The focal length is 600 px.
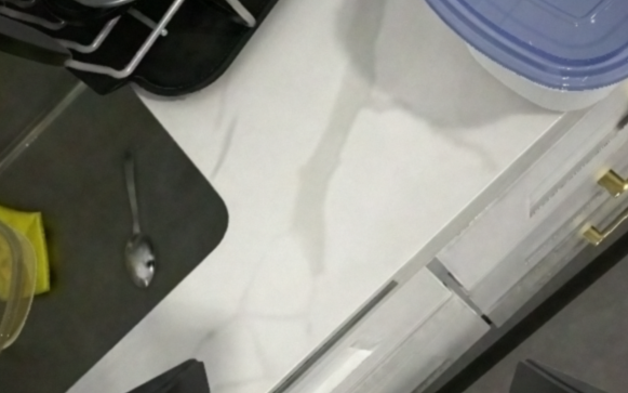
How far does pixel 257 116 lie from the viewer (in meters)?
0.364

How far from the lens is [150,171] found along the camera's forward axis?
2.197 ft

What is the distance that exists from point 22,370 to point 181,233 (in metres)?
0.234

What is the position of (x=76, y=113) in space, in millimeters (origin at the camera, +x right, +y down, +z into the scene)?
(-281, -98, 725)

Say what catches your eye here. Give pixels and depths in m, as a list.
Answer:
- steel spoon (145, 257): 0.635 m

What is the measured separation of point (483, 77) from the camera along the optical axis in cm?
32.3

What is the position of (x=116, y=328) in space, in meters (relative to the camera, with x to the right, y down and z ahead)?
(-0.207, 0.138, 0.635)

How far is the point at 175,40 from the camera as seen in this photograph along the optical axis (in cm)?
39.2

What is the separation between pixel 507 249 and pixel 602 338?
2.392 feet

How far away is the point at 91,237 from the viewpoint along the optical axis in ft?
2.219

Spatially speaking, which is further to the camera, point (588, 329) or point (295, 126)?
point (588, 329)

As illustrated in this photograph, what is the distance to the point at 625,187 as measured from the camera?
629 mm

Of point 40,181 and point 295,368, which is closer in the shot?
point 295,368

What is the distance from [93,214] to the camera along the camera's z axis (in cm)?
68.3

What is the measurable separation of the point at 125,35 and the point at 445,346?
560 mm

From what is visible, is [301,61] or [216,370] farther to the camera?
[301,61]

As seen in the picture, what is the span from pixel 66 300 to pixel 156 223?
0.134 metres

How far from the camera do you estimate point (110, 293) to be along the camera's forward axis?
2.131 ft
